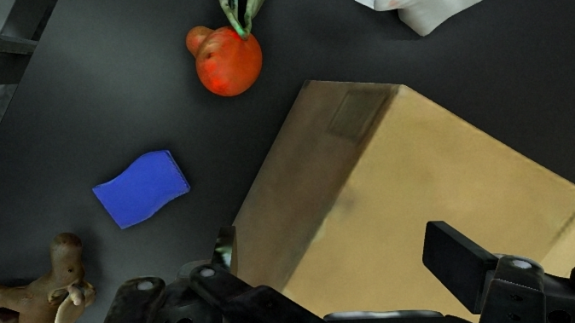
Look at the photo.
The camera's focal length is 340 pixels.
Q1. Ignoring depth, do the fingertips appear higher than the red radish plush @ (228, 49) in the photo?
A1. No.

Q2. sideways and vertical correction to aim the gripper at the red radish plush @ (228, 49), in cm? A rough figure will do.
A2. Left by 6cm / up by 10cm.

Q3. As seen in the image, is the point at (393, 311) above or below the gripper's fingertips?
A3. Below.

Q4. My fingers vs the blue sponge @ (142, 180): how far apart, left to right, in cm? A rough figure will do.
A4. Left by 18cm.

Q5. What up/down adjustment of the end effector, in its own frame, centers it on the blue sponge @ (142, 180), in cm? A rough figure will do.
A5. Down by 6cm.

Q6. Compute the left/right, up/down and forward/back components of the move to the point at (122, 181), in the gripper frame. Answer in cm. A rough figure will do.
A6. Left by 20cm / down by 6cm / forward by 28cm.

